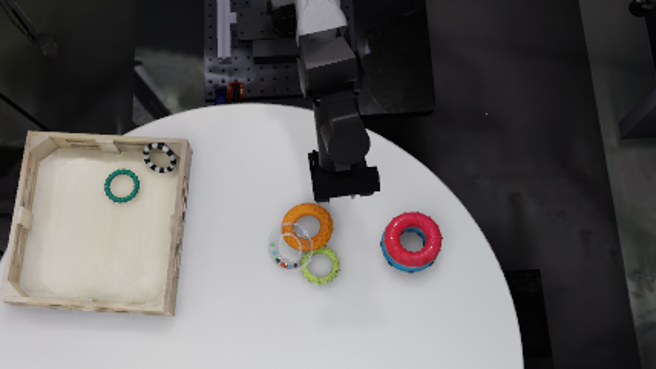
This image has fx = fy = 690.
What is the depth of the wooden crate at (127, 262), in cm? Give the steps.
True size ≈ 30.5 cm
Opposite edges: (86, 310), (105, 134)
Size in pixels = √((105 − 86)² + (310 − 134)²) = 177 px
Distance from the camera = focal length × true size / size in pixels = 690 × 30.5 / 177 = 118.9 cm
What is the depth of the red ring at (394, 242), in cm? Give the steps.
True size ≈ 9.2 cm
Opposite edges: (387, 252), (438, 227)
Size in pixels = √((438 − 387)² + (252 − 227)²) = 57 px
Distance from the camera = focal length × true size / size in pixels = 690 × 9.2 / 57 = 111.4 cm
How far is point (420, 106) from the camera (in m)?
1.346
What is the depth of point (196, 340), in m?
1.148
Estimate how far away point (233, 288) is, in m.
1.167
